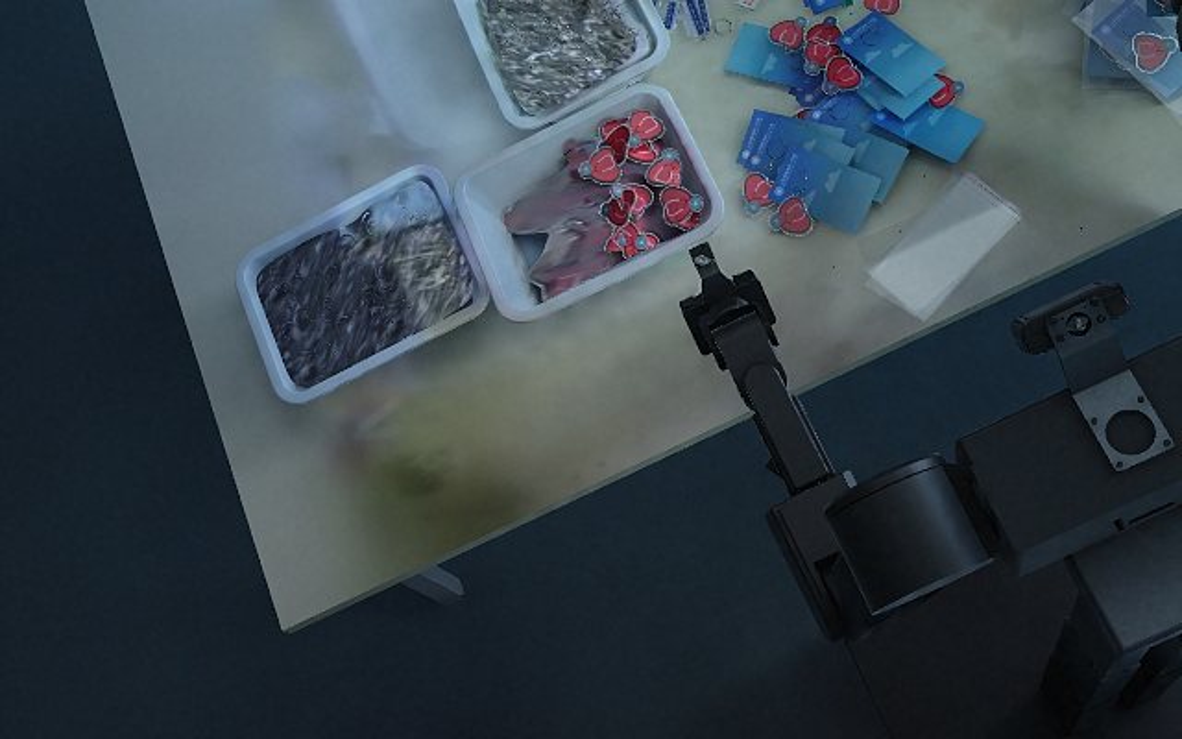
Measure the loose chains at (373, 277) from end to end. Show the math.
Real size ≈ 28.9 cm
Edges: (271, 333), (454, 235)
Size in the image = √((454 - 271)² + (333 - 235)²) = 208 px
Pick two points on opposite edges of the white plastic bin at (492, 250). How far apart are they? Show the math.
Real size ≈ 32.9 cm
Edges: (476, 257), (697, 147)
Size in the image = √((697 - 476)² + (257 - 147)²) = 247 px
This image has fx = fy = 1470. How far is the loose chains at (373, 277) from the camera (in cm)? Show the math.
Distance from the camera = focal length · real size / size in the image = 1470 · 28.9 / 208 = 204.2 cm
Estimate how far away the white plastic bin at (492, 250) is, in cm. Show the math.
Distance from the camera = focal length · real size / size in the image = 1470 · 32.9 / 247 = 195.8 cm
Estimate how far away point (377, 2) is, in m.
2.248
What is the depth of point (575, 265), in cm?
197.9
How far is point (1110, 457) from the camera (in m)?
1.228
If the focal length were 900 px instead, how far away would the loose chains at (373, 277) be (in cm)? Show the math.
Distance from the camera = focal length · real size / size in the image = 900 · 28.9 / 208 = 125.0 cm
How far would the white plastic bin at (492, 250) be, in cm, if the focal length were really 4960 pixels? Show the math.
Distance from the camera = focal length · real size / size in the image = 4960 · 32.9 / 247 = 660.7 cm
